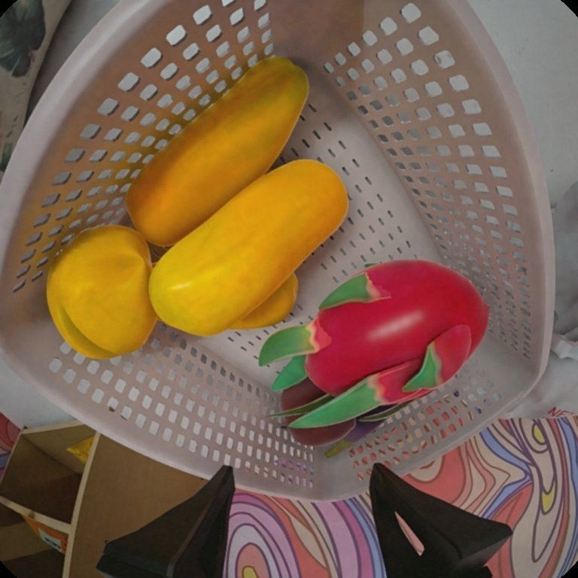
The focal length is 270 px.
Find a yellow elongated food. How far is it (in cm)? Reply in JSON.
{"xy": [197, 293], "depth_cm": 10.1}
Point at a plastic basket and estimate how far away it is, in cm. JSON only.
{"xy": [515, 373], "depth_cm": 18.2}
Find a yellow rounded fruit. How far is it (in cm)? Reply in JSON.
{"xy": [104, 324], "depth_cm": 9.9}
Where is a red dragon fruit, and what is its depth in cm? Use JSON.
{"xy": [428, 308], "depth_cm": 12.5}
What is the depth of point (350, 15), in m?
0.070
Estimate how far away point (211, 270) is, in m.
0.102
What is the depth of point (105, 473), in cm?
20.7
